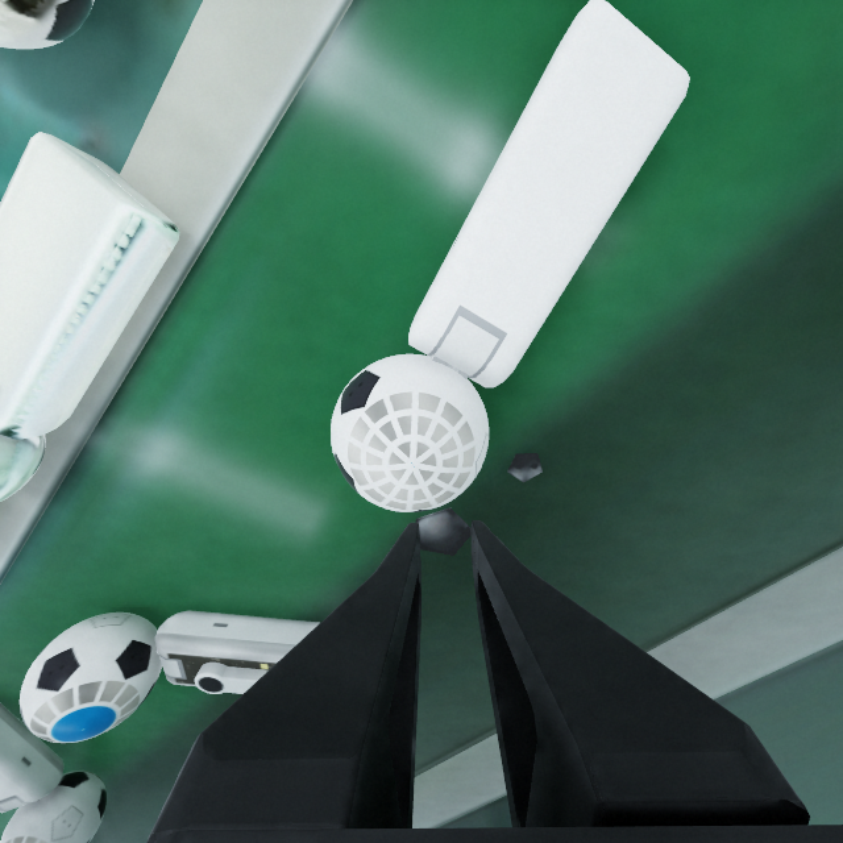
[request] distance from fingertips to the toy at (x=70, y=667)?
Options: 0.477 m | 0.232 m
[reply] 0.232 m
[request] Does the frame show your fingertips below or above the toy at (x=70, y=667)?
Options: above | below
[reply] above
